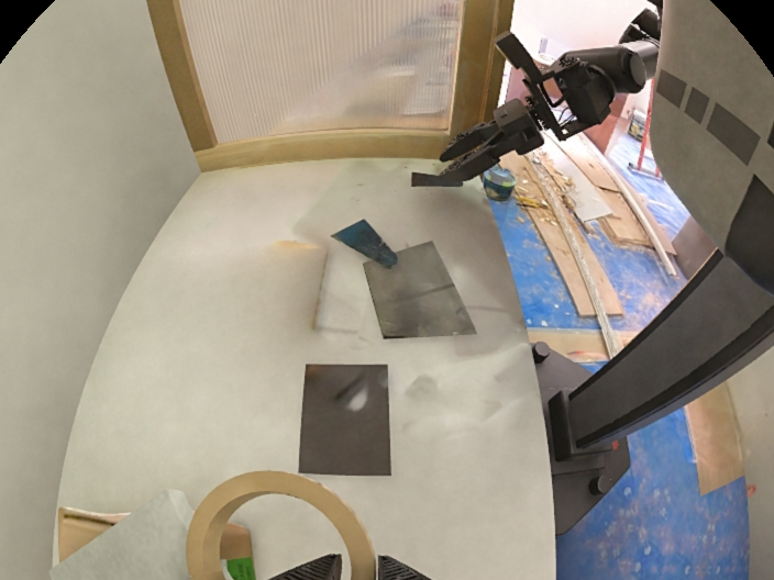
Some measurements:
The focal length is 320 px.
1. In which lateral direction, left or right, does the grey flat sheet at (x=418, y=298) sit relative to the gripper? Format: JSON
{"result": "right"}
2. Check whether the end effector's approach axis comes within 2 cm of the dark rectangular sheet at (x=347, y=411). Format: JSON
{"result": false}
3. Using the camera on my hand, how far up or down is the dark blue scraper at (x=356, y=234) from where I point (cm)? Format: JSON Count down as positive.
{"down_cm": -25.9}
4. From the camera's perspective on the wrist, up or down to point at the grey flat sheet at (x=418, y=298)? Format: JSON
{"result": "up"}
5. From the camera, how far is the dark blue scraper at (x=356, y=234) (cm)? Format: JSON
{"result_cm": 41.5}
